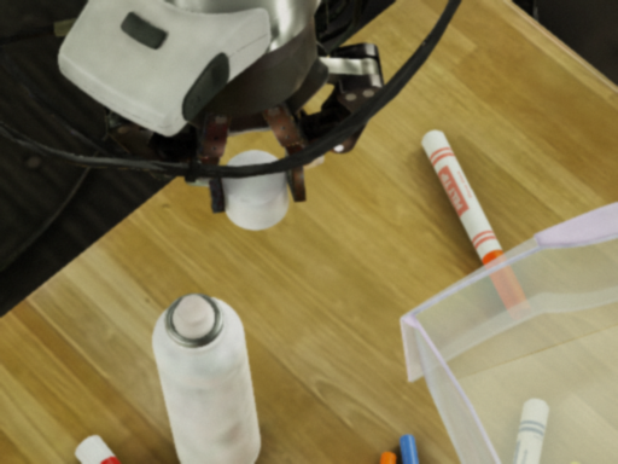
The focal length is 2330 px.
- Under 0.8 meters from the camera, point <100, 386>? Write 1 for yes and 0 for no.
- 0
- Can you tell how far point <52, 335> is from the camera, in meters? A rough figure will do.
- approximately 1.4 meters
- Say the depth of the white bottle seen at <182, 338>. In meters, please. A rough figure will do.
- approximately 1.2 meters
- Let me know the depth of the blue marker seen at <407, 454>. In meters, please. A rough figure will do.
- approximately 1.3 meters
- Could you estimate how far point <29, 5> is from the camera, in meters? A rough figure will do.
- approximately 2.5 meters
